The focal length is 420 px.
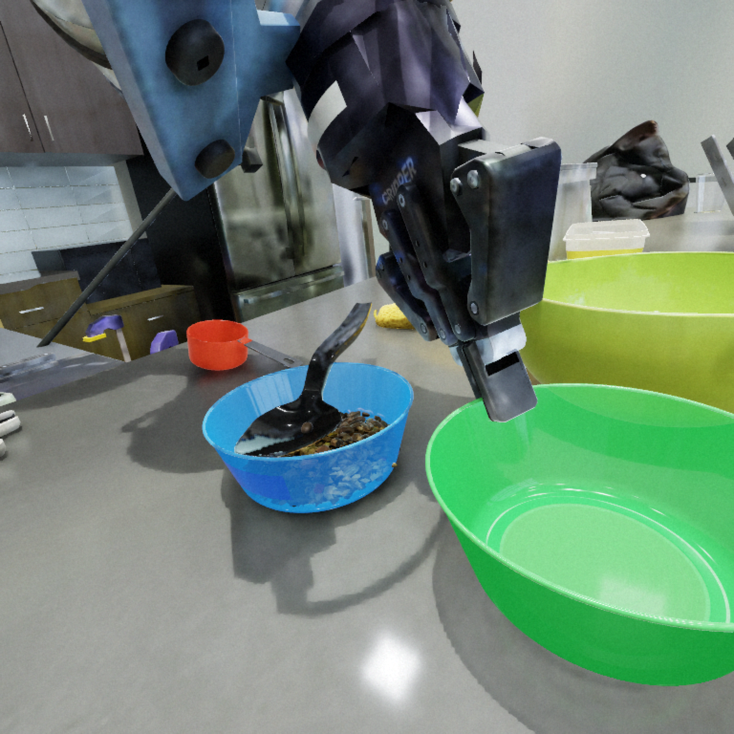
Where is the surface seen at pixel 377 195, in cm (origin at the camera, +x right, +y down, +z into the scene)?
(0.5, -8.3, 20.4)

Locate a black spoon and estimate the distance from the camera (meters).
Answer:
[284,422], 0.265 meters

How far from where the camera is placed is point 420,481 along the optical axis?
0.239m

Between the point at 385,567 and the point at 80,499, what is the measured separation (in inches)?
7.71

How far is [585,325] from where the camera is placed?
0.217 meters

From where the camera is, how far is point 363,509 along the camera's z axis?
0.222m

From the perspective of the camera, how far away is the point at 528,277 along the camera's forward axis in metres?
0.152

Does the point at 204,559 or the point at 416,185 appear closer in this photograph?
the point at 416,185

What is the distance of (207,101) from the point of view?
0.533ft

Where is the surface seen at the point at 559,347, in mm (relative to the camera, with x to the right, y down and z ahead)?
(107, -11, 235)

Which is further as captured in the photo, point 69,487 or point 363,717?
point 69,487

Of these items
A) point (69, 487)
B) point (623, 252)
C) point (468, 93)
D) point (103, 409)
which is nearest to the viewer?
point (468, 93)

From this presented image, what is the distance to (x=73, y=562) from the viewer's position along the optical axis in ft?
0.684

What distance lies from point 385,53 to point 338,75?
0.061 feet

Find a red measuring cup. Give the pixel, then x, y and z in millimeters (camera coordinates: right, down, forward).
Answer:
(230, 348), at (-139, -19, 432)

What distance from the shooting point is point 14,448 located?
32.9 cm

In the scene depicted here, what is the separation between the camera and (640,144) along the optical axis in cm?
139.4

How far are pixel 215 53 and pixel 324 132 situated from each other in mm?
47

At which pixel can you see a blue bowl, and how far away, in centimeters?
[226,426], 25.8 centimeters

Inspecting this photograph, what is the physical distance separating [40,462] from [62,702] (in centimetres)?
21.1
